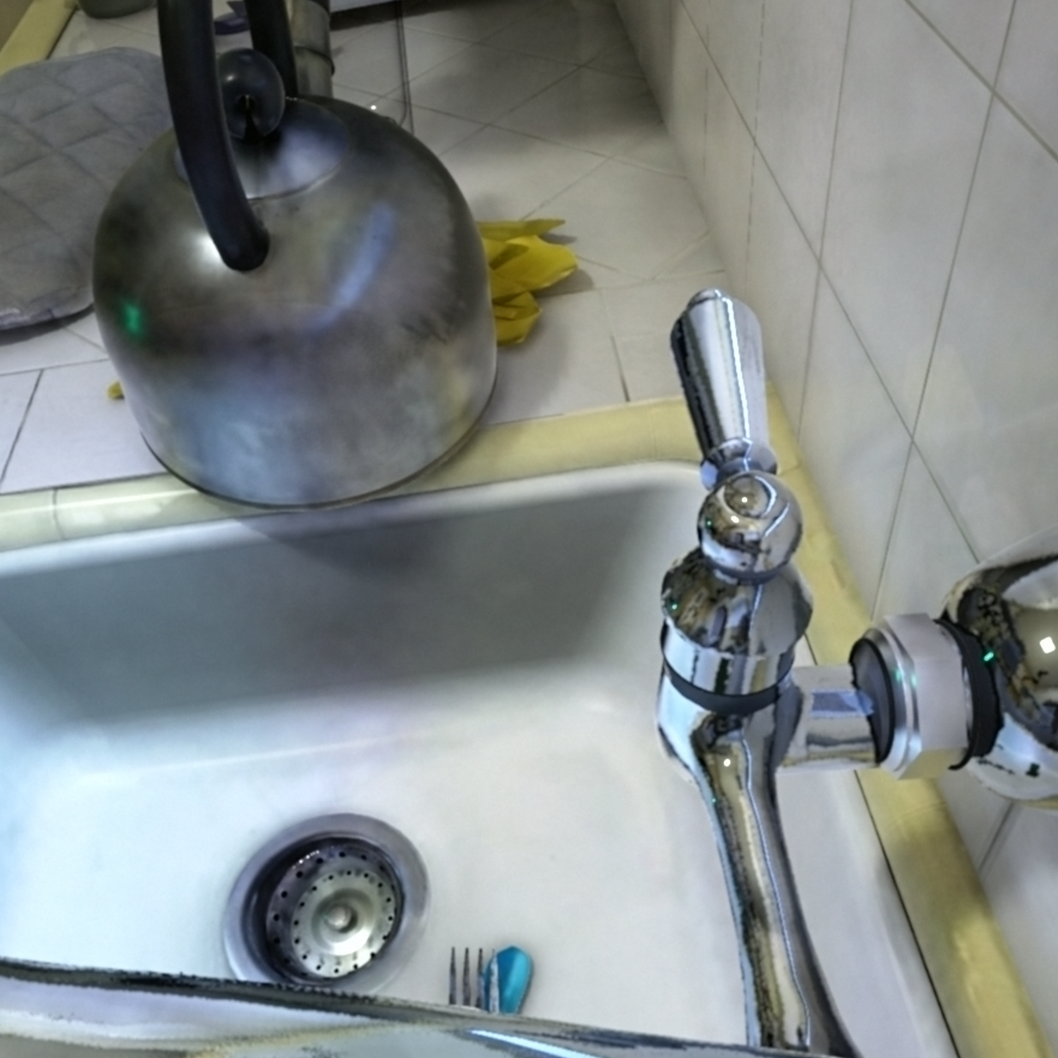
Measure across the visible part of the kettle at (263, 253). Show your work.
True span ≈ 17.2 cm
Opposite edges: (92, 253), (486, 253)
Span in the image = 486 - 92 = 394 px
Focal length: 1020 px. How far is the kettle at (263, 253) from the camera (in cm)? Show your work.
Depth = focal length · true span / span in the image = 1020 · 17.2 / 394 = 44.5 cm
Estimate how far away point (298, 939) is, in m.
0.573
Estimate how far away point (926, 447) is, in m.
0.323
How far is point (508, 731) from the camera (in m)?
0.601
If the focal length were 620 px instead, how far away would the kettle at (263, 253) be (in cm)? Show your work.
Depth = focal length · true span / span in the image = 620 · 17.2 / 394 = 27.1 cm
